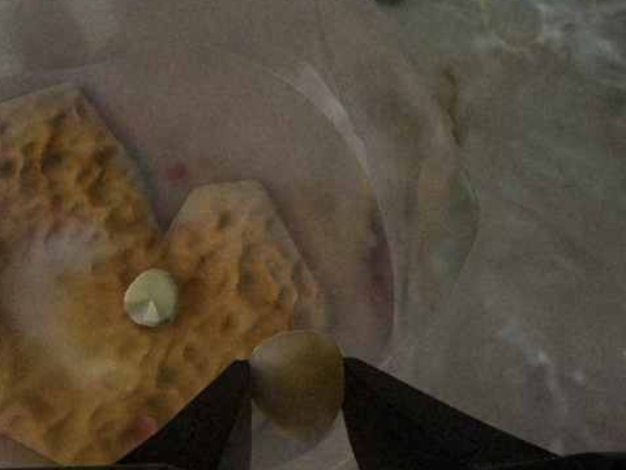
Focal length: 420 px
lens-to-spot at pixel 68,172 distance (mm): 172
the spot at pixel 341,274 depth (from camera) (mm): 186
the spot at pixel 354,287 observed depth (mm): 185
